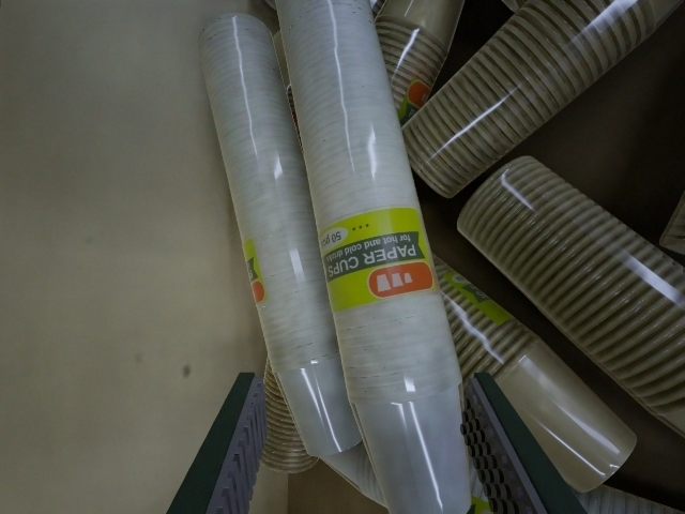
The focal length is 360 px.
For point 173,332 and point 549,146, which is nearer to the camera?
point 549,146

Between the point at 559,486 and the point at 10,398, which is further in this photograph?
the point at 10,398

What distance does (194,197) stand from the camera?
256 millimetres

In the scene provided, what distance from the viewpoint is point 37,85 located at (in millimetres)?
190

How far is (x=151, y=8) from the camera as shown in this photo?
0.769ft

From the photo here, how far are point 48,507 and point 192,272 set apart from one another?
14.6cm

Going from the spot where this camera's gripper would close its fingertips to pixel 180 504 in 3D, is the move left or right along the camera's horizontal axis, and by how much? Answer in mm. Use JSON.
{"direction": "left", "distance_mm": 40}

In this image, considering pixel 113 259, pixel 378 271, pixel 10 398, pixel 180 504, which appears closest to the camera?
pixel 180 504

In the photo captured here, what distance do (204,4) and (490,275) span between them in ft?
0.910

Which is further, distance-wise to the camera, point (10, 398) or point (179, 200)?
point (179, 200)

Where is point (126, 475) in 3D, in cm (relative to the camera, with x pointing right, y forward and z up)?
(-13.2, 22.0, -13.4)

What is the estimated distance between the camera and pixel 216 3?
27.1cm

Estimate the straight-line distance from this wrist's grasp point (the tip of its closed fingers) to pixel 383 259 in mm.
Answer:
55

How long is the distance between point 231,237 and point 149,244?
6.1 centimetres

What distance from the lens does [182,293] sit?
24.9cm

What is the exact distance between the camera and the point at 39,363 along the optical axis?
7.44 inches

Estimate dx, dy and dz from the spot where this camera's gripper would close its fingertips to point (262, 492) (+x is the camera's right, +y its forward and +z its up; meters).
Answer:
(-0.073, 0.179, -0.150)

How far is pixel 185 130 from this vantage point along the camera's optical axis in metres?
0.251

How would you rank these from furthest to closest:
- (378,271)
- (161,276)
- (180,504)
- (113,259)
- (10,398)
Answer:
(161,276)
(113,259)
(10,398)
(378,271)
(180,504)

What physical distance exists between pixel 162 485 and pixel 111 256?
0.154 m

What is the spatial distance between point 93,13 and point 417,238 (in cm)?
22.9

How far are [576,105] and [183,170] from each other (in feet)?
0.800

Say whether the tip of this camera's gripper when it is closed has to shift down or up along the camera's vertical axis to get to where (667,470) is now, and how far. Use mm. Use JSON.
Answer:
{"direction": "down", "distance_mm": 52}

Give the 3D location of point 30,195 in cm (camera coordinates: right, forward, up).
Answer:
(-16.2, 18.7, 3.2)

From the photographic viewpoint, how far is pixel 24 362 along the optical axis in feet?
0.605

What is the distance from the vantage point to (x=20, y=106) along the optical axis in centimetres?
18.4

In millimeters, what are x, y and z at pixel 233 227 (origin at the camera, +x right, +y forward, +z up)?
(-85, 281, 23)
